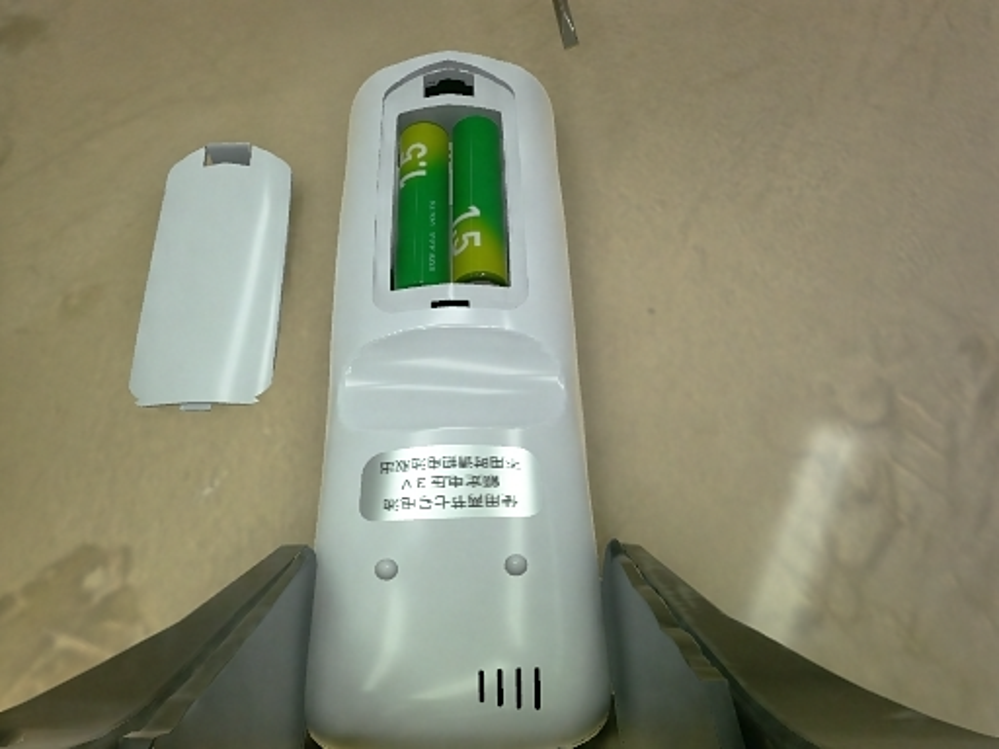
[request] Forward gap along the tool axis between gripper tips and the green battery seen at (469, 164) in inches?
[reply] 2.9
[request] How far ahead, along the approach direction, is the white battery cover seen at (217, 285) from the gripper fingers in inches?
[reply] 2.4
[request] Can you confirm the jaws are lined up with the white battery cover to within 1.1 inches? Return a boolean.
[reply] false
